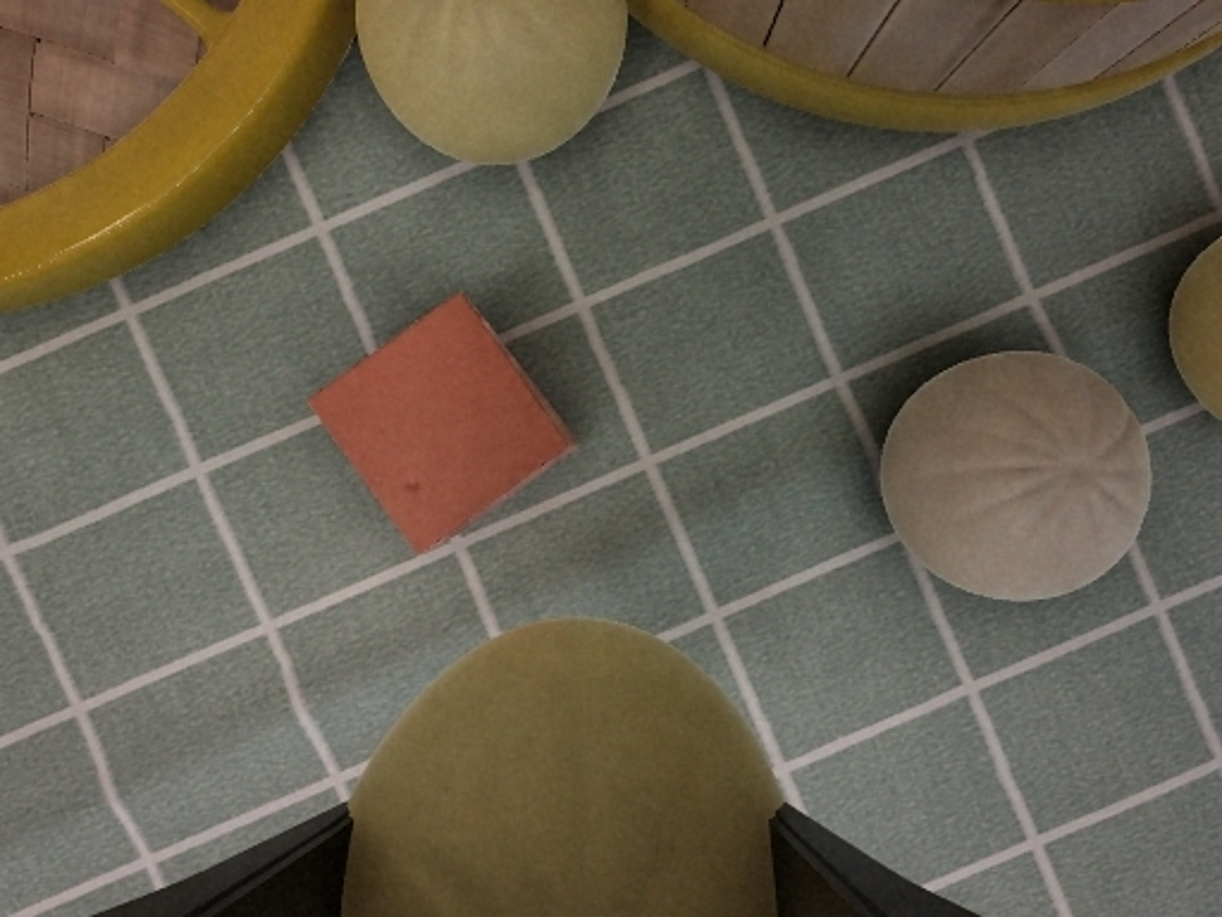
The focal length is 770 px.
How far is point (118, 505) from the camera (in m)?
0.175
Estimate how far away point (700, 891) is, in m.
0.074
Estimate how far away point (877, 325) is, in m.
0.175
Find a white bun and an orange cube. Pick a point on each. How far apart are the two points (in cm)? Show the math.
White bun: pixel (1017, 431), depth ~ 14.1 cm
Orange cube: pixel (399, 423), depth ~ 14.1 cm
Gap in the image plane ~ 11.3 cm
Depth gap = 14.1 - 14.1 = 0.0 cm
Distance = sqrt(gap in the image plane**2 + depth gap**2) = sqrt(11.3**2 + 0.0**2) = 11.3 cm
